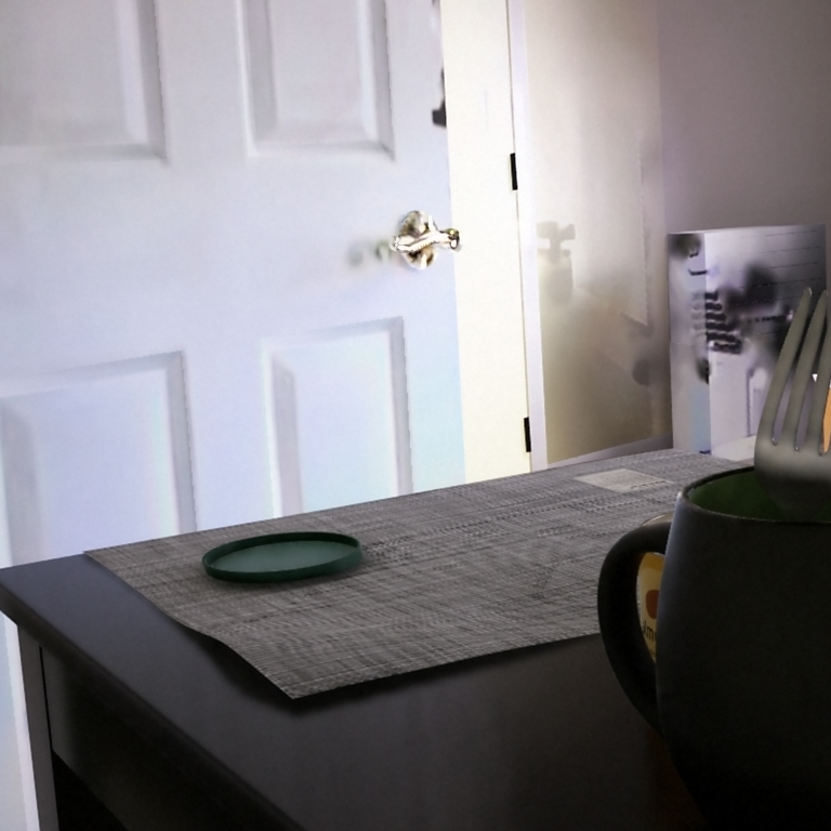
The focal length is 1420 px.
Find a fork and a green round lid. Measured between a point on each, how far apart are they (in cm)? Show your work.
Fork: pixel (810, 476), depth ≈ 37.0 cm
Green round lid: pixel (237, 555), depth ≈ 81.0 cm
Offset across the image ≈ 25.3 cm
Depth offset = 81.0 − 37.0 = 44.0 cm
Distance = √(offset across the image² + depth offset²) = √(25.3² + 44.0²) = 50.8 cm
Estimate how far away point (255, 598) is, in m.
0.731
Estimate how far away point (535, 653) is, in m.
0.627
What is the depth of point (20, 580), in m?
0.797
